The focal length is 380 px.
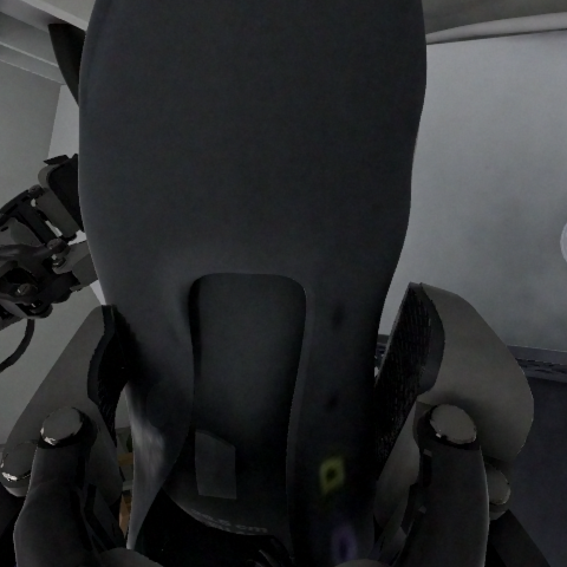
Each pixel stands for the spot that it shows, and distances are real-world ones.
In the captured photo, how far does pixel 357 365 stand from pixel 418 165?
0.846 feet

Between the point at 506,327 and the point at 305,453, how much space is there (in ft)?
0.716

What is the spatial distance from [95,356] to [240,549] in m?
0.075

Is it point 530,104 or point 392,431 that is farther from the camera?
point 530,104

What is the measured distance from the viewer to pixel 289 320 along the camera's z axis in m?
0.086

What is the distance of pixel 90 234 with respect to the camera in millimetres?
106

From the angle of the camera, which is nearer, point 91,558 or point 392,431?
point 91,558

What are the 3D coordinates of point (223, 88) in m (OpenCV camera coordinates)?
(-0.012, -0.037, 0.071)

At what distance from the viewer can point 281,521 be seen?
120 millimetres

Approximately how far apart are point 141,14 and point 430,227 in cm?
26.6

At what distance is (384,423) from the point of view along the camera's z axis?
117 millimetres

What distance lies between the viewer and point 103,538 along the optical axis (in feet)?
0.218

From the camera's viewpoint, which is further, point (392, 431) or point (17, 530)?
point (392, 431)

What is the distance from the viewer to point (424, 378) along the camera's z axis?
0.270ft

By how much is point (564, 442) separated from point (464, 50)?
26.5cm

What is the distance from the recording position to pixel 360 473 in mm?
105

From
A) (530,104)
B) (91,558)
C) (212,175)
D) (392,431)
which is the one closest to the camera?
(91,558)

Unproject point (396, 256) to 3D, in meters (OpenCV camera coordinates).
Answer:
(0.027, -0.007, 0.098)

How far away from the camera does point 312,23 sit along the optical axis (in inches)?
2.75

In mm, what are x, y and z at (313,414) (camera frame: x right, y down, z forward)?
(6, 29, 87)

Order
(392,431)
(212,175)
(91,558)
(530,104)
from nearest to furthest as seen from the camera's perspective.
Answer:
(91,558) < (212,175) < (392,431) < (530,104)

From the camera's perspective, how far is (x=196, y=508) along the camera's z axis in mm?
118

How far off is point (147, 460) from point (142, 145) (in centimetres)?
8.8
